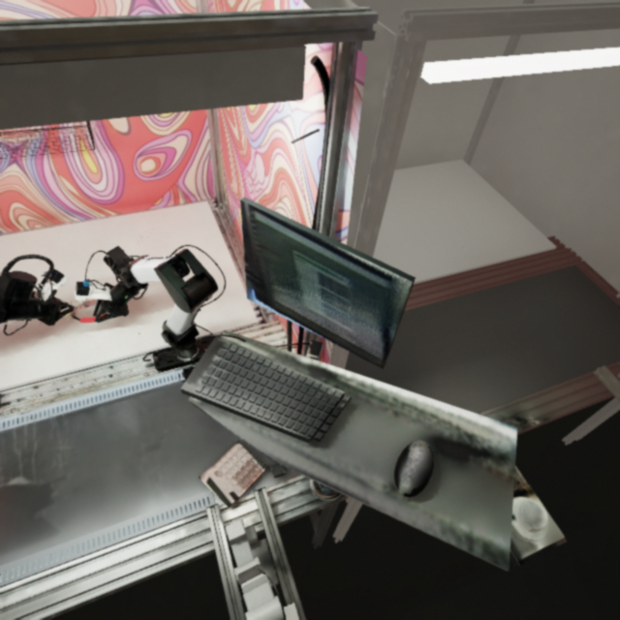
What is the depth value of the surface at (6, 497)?
(A) 206.5 cm
(B) 103.0 cm
Answer: B
For this image, determine the depth of the pink calculator at pixel (236, 472).
(A) 24.5 cm
(B) 229.9 cm
(C) 109.0 cm
(D) 51.7 cm
Answer: C
Determine whether the surface at (102, 487) or the surface at (275, 66) is closer to the camera.
(A) the surface at (275, 66)
(B) the surface at (102, 487)
Answer: A
Is the surface at (98, 264) in front of the surface at (222, 207), as seen from the camera?
(A) No
(B) Yes
Answer: B
What's the depth of the surface at (109, 420) in this frame?
(A) 16.2 cm
(B) 31.3 cm
(C) 117.1 cm
(D) 60.6 cm
Answer: C
